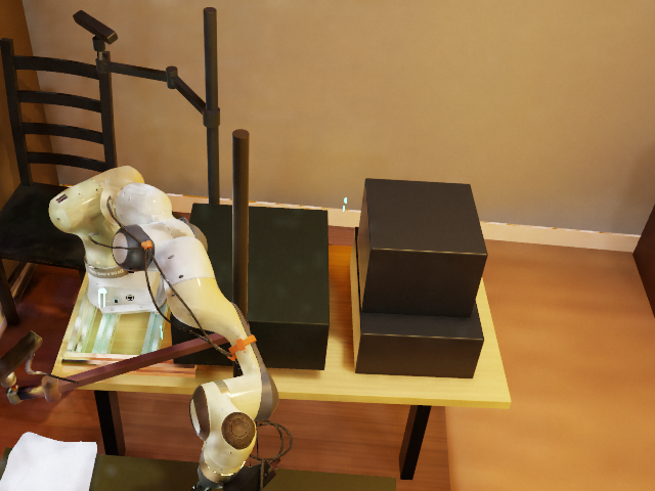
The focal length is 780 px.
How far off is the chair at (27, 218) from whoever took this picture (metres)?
2.98 m.
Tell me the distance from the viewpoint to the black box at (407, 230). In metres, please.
1.97 m.
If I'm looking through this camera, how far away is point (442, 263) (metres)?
1.94 m.
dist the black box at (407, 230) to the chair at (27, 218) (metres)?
1.68 m.
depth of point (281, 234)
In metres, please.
2.19 m.
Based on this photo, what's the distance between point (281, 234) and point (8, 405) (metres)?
1.39 m.
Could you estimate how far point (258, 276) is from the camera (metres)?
2.05 m.
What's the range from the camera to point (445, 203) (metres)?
2.07 m.
